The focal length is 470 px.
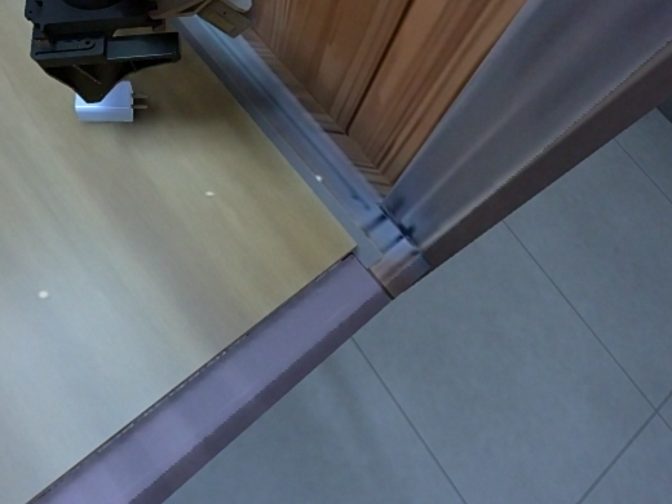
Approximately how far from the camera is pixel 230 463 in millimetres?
1060

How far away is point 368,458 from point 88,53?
1051mm

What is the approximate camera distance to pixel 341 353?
47.01 inches

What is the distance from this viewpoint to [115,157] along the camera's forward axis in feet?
1.47

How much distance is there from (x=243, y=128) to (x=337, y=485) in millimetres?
898

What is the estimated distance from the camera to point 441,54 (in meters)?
0.38

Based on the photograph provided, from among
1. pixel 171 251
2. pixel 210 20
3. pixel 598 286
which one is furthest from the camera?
pixel 598 286

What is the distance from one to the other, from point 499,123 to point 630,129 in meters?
1.68

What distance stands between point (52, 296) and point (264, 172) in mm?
221

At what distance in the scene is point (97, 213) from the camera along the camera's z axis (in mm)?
427

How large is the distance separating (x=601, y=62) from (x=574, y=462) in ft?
4.14

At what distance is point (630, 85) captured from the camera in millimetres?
255

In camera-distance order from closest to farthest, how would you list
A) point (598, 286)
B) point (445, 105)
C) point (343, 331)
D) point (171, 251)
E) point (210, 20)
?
point (210, 20) → point (445, 105) → point (171, 251) → point (343, 331) → point (598, 286)

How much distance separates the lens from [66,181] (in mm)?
429

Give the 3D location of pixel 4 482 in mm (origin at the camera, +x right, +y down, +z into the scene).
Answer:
(-244, 168, 352)

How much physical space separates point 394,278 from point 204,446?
0.784 feet

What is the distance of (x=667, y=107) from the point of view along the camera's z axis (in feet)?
5.69

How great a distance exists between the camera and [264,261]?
45.1cm

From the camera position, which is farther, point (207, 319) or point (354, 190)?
point (354, 190)

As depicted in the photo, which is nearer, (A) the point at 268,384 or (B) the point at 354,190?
(A) the point at 268,384

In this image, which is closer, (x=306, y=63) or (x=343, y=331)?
(x=343, y=331)

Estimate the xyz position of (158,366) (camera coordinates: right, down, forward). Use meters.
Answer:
(-0.150, 0.095, 0.400)

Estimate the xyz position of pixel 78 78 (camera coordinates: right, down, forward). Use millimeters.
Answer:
(-207, -140, 364)
